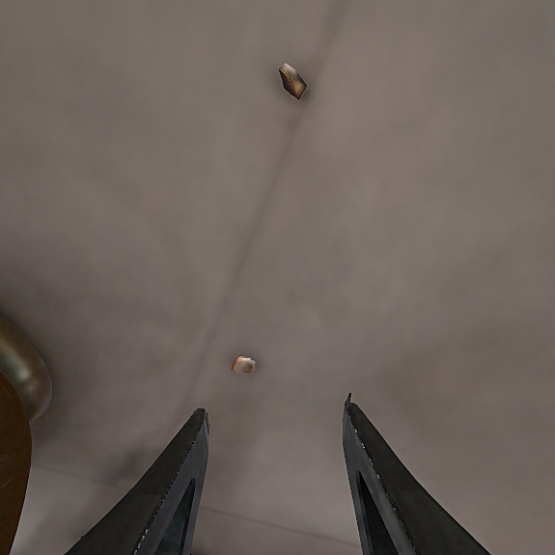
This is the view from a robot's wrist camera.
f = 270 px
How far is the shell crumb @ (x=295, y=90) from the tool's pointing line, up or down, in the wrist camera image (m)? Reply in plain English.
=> Aligning the fingers with the shell crumb @ (x=295, y=90), as seen in the wrist camera, takes a vertical move of 0.103 metres up.
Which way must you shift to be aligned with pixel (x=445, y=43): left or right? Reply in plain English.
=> In the photo, pixel (x=445, y=43) is found to the right of the gripper.
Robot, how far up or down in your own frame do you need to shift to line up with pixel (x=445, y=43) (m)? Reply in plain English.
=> Seen from the wrist camera, pixel (x=445, y=43) sits off the gripper axis vertically, at 0.114 metres up.
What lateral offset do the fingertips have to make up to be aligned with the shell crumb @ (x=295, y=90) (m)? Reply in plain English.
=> The side-to-side move that centers the gripper on the shell crumb @ (x=295, y=90) is 0.007 metres right.
